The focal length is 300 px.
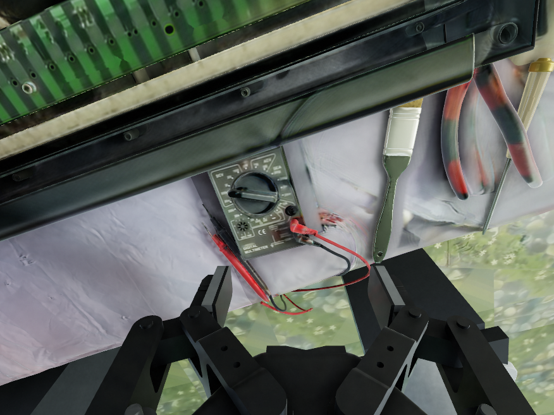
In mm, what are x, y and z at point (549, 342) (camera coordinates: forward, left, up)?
(1138, -1129, -561)

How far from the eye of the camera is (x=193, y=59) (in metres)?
0.204

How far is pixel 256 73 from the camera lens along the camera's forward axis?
21.7cm

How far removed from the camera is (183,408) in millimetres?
1228

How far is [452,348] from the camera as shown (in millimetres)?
118

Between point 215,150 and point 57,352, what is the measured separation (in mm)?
326

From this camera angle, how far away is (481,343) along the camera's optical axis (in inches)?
4.29

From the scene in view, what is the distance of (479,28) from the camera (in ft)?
0.628

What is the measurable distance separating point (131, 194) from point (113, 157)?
3.4cm

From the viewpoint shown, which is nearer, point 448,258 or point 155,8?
point 155,8

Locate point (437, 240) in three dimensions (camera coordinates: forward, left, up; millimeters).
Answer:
(283, -158, -33)

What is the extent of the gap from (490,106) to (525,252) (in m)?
1.014

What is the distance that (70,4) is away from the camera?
0.171 meters

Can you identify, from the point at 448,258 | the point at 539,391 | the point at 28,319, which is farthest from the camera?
the point at 539,391

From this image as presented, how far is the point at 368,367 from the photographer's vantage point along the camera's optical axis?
95mm

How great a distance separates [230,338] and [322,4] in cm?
21.3

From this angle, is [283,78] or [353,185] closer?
[283,78]
